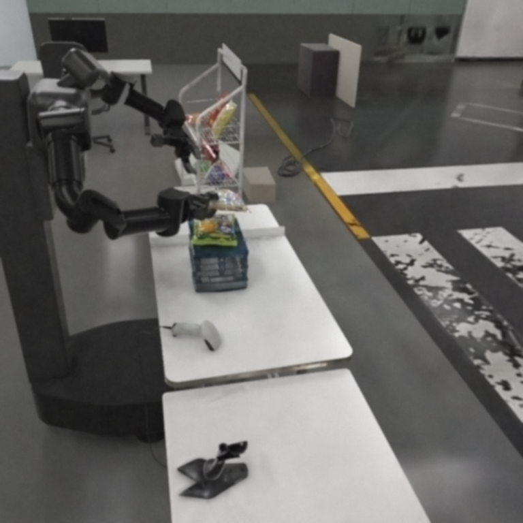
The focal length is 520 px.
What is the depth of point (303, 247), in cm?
382.3
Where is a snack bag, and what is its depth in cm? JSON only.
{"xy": [228, 199], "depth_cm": 190.1}
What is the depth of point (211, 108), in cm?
283.0
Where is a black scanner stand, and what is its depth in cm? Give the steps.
Pixel: (217, 481)
Edges: (208, 459), (225, 490)
Apparent size = sqrt((225 - 208)^2 + (490 - 459)^2) = 35 px
Real size: about 8.4 cm
Depth = focal length * real size / apparent size = 520 * 8.4 / 35 = 124.8 cm
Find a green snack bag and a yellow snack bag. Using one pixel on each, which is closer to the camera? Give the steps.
Green snack bag: at (226, 235), depth: about 189.5 cm
Yellow snack bag: at (228, 110), depth: about 295.7 cm
Compare the depths: 189.5 < 295.7
Closer: green snack bag
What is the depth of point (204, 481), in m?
1.271
